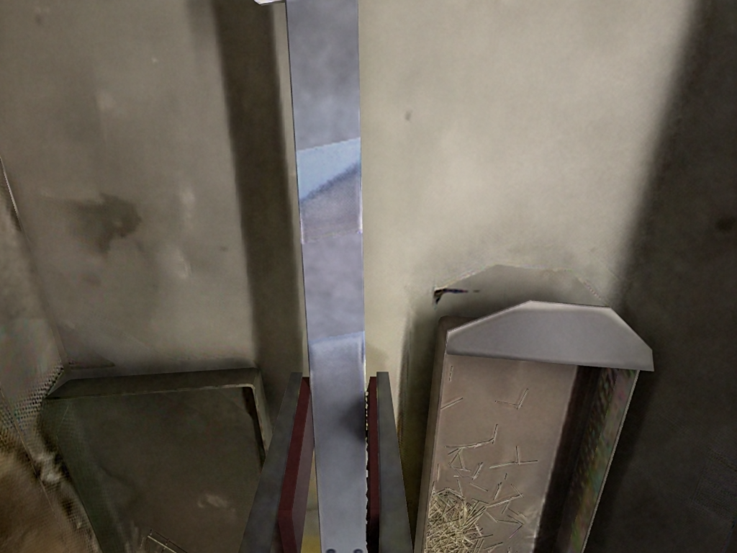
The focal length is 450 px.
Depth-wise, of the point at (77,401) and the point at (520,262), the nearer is the point at (520,262).
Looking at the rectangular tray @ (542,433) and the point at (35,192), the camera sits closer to the point at (35,192).
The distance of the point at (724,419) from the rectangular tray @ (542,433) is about 0.074 m.
